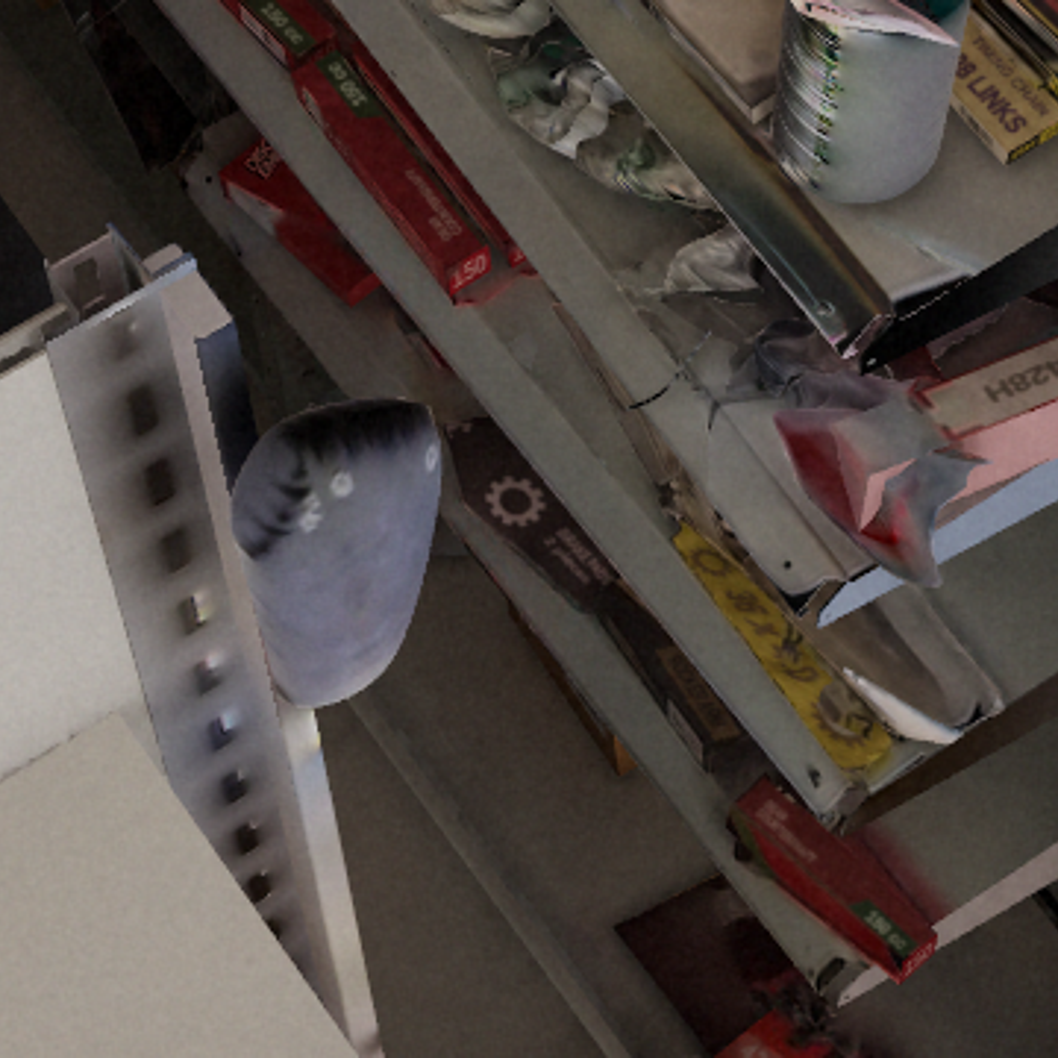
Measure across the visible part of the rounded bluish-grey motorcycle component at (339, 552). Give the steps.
Physical span ≈ 7.4 cm
Endpoints: (238, 552), (428, 552)
Span in pixels = 428 − 238 = 190 px
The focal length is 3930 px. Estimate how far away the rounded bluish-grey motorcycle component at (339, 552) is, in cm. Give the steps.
Depth = focal length × physical span / span in pixels = 3930 × 7.4 / 190 = 153.1 cm
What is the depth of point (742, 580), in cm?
250.6
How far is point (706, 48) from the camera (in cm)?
199.1
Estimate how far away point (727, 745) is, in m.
2.750
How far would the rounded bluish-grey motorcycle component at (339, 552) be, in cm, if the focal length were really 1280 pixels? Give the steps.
Depth = focal length × physical span / span in pixels = 1280 × 7.4 / 190 = 49.9 cm
